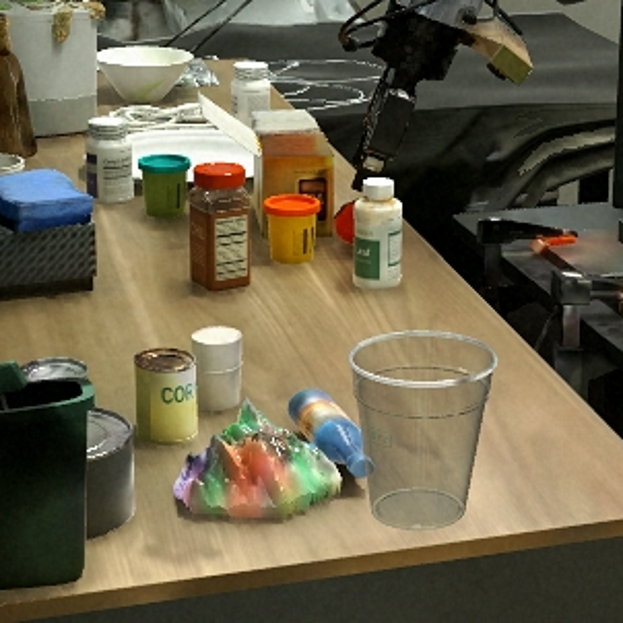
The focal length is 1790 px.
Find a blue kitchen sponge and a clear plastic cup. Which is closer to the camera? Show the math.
Blue kitchen sponge: at (40, 205), depth ~ 149.3 cm
Clear plastic cup: at (419, 479), depth ~ 110.8 cm
Depths: 110.8 < 149.3
Answer: clear plastic cup
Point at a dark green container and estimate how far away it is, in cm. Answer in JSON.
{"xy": [1, 506], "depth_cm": 101.6}
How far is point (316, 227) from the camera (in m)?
1.72
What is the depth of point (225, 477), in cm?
113.2
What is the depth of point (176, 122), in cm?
214.7
